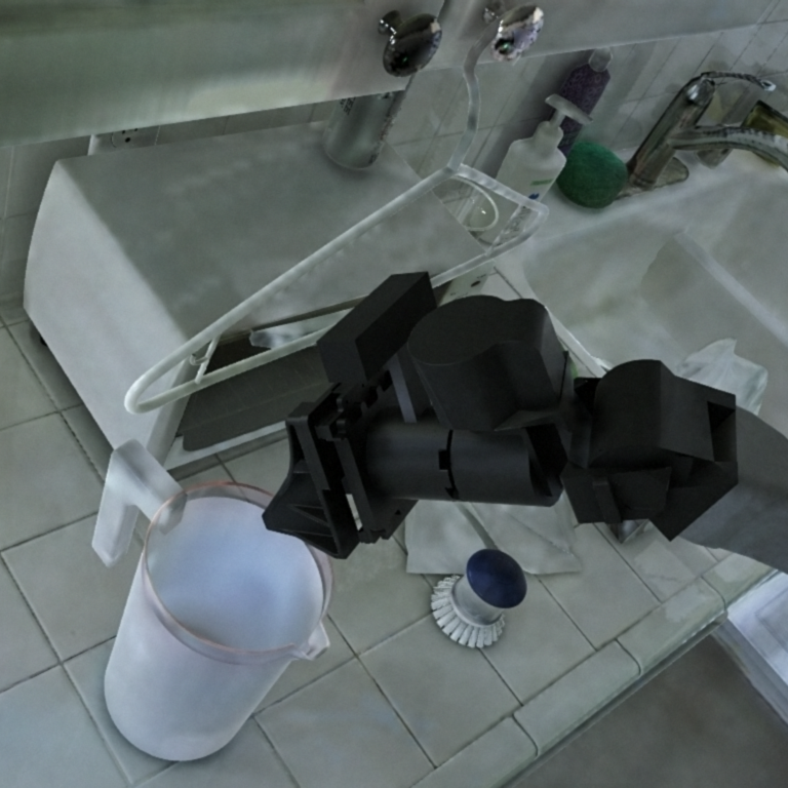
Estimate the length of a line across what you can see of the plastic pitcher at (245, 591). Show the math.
Actual size ≈ 13.8 cm
Edges: (127, 601), (334, 584)
Apparent size = √((334 - 127)² + (601 - 584)²) = 208 px
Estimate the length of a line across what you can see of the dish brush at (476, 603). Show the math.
Actual size ≈ 9.3 cm
Edges: (443, 630), (521, 568)
Apparent size = √((521 - 443)² + (630 - 568)²) = 100 px
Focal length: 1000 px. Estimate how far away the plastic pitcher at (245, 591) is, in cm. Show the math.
Depth = focal length · actual size / apparent size = 1000 · 13.8 / 208 = 66.3 cm
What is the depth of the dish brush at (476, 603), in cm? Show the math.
Depth = focal length · actual size / apparent size = 1000 · 9.3 / 100 = 93.0 cm
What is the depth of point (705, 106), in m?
1.437
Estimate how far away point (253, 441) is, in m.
0.986
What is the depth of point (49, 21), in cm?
39.5
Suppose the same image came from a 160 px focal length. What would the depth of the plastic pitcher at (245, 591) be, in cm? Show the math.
Depth = focal length · actual size / apparent size = 160 · 13.8 / 208 = 10.6 cm
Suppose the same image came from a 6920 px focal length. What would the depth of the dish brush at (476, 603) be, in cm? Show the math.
Depth = focal length · actual size / apparent size = 6920 · 9.3 / 100 = 643.6 cm
